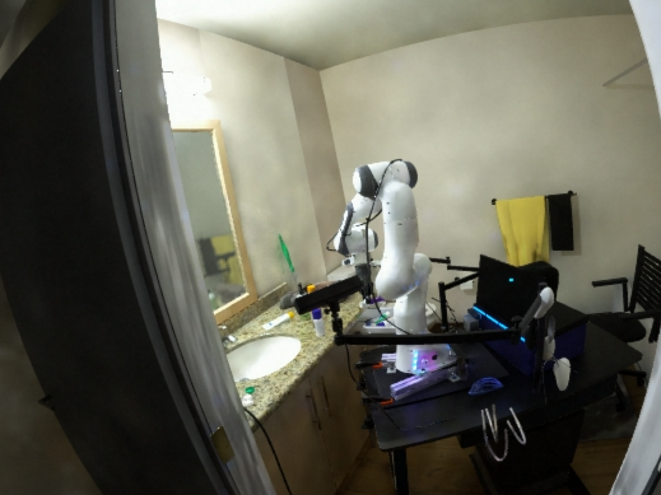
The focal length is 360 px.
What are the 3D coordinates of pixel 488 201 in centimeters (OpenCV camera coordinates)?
(122.8, -35.1, 255.8)

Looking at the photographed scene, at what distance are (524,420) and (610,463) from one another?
2.777 ft

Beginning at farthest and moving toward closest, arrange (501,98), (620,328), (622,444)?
(501,98) > (620,328) > (622,444)

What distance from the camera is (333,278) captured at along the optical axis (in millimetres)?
2532

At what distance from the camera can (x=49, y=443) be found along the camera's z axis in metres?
1.153

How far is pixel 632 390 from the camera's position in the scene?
1.505 meters

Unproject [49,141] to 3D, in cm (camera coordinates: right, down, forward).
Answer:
(-64.9, -24.6, 61.4)

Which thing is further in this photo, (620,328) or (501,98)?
(501,98)

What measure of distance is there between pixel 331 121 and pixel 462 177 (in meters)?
1.199

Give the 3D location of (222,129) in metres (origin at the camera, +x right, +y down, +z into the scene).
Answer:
(-0.563, -0.623, 1.730)

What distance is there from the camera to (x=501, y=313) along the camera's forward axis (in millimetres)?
1212

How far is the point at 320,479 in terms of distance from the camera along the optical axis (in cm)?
129.0

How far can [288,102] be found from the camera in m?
2.349

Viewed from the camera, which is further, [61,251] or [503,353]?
[503,353]

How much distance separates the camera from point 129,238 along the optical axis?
612mm

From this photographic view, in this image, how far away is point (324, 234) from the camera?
265.7 cm

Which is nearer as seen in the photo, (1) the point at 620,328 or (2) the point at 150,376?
(2) the point at 150,376

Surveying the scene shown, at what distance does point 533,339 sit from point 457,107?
6.852 feet

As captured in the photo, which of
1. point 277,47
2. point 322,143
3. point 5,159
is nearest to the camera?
point 5,159

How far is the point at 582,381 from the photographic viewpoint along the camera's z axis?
0.914 meters

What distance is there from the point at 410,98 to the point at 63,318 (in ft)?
8.787

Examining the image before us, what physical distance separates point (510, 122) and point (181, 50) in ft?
7.427

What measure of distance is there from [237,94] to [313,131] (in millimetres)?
897
